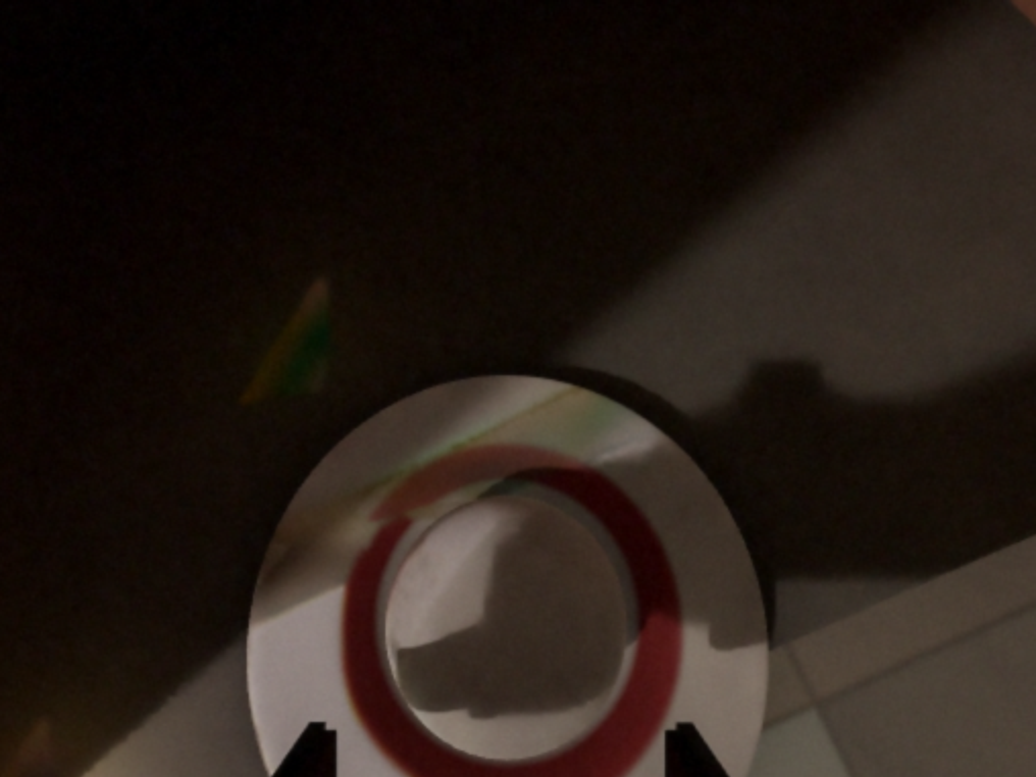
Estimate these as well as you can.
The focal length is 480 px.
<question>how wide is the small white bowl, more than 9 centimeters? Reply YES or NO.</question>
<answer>NO</answer>
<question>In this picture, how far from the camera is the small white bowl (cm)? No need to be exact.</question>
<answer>13 centimeters</answer>
